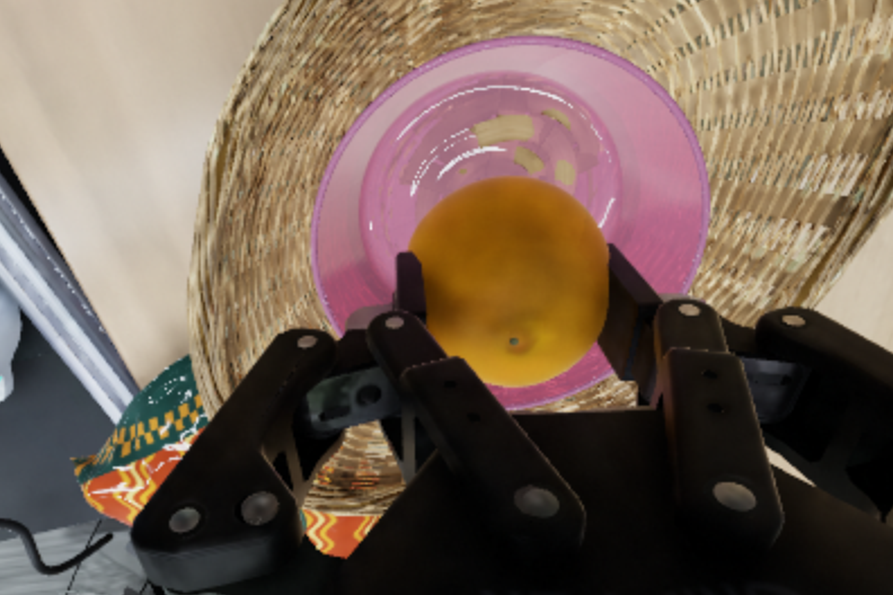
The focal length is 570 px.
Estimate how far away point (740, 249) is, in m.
0.186
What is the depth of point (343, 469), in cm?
22.1
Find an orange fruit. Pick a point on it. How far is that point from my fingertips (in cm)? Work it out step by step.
Where the fingertips would meet: pixel (500, 272), depth ≈ 16.7 cm
Orange fruit: pixel (497, 235), depth ≈ 13.7 cm
Forward = object depth - fingertip depth = 13.7 - 16.7 = -3.0 cm
Right of the fingertips ≈ -0.7 cm
Down from the fingertips ≈ -0.4 cm
Total distance = √(forward² + right² + down²) = √((-3.0)² + (-0.7)² + (-0.4)²) = 3.1 cm
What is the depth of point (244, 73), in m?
0.147
